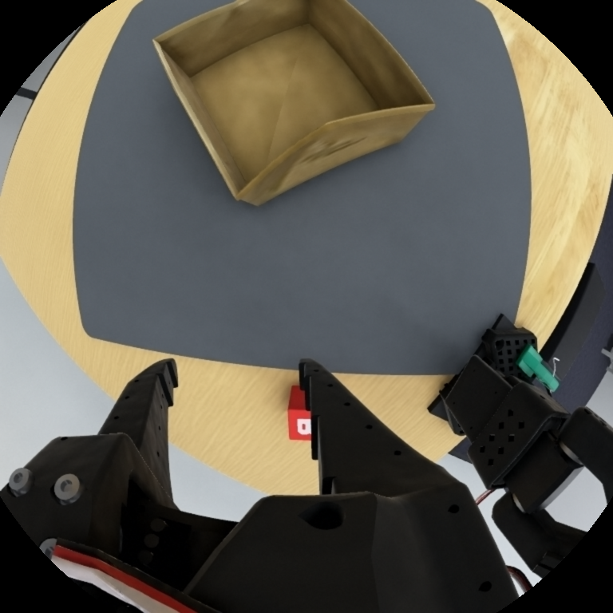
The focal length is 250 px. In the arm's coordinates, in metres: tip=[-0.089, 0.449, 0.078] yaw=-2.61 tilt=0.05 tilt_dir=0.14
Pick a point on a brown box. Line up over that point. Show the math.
Brown box: pixel (239, 57)
Where the gripper would land: (286, 311)
Offset right in the picture ≈ -0.036 m
Offset up in the picture ≈ 0.189 m
Picture right, in the arm's axes = (cos(yaw), sin(yaw)) = (cos(-2.61), sin(-2.61)) = (-0.862, -0.507)
Picture up, in the arm's axes = (-sin(yaw), cos(yaw)) = (0.507, -0.862)
Move = offset right × picture right + offset up × picture up = -0.036 × (-0.862, -0.507) + 0.189 × (0.507, -0.862) = (0.127, -0.145) m
Goal = tip + move = (-0.089, 0.449) + (0.127, -0.145) = (0.038, 0.304) m
Length of the move = √(0.127² + (-0.145)²) = 0.193 m
Already lined up (within 0.02 m)? 0.193 ≥ 0.02, so no
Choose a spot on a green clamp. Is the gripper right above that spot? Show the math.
Green clamp: pixel (531, 363)
Where the gripper would land: (286, 311)
Offset right in the picture ≈ 0.196 m
Offset up in the picture ≈ -0.034 m
Picture right, in the arm's axes = (cos(yaw), sin(yaw)) = (cos(-2.61), sin(-2.61)) = (-0.862, -0.507)
Picture up, in the arm's axes = (-sin(yaw), cos(yaw)) = (0.507, -0.862)
Move = offset right × picture right + offset up × picture up = 0.196 × (-0.862, -0.507) + (-0.034) × (0.507, -0.862) = (-0.186, -0.070) m
Goal = tip + move = (-0.089, 0.449) + (-0.186, -0.070) = (-0.275, 0.379) m
Length of the move = √((-0.186)² + (-0.070)²) = 0.199 m
Lined up (within 0.02 m)? 0.199 ≥ 0.02, so no
